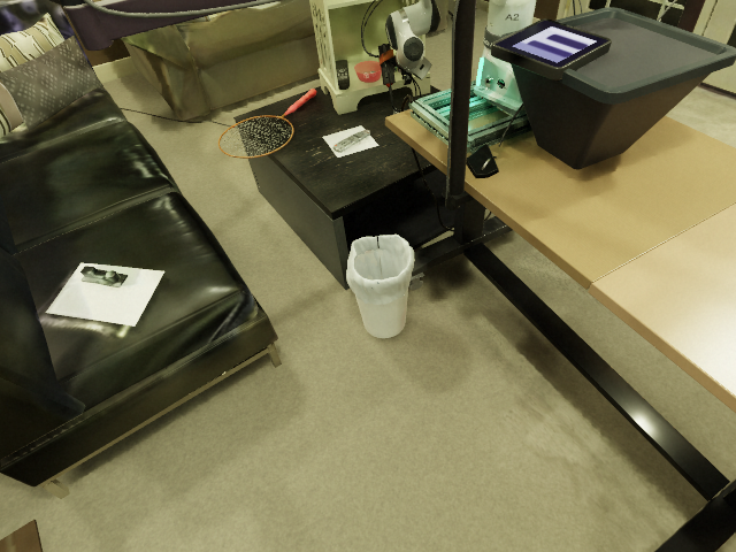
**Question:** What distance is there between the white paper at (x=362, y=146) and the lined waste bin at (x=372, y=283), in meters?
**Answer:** 0.65 meters

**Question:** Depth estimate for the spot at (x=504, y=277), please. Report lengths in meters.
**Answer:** 1.64 meters

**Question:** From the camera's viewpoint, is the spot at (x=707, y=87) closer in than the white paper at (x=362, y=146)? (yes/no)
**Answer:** no

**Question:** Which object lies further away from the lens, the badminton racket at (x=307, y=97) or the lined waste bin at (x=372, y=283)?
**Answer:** the badminton racket

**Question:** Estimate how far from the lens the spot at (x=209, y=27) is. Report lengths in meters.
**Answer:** 2.68 meters

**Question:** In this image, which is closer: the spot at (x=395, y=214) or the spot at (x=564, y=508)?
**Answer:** the spot at (x=564, y=508)

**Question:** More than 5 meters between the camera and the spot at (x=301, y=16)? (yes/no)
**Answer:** no

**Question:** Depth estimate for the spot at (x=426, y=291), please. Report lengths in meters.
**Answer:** 1.77 meters

